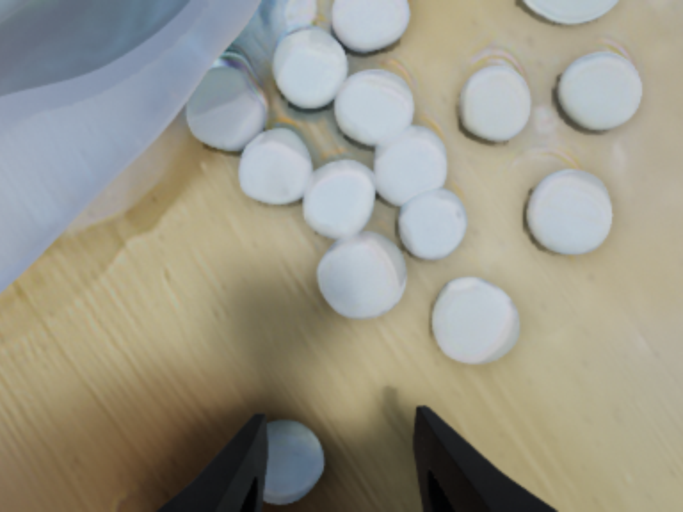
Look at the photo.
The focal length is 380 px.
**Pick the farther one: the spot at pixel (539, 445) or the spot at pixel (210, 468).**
Looks like the spot at pixel (539, 445).

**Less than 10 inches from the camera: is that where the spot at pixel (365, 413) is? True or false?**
True

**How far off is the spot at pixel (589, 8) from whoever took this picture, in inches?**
5.2 inches.

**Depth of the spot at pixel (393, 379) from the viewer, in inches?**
I'd estimate 5.1 inches.

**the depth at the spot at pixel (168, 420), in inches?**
Its depth is about 5.1 inches.

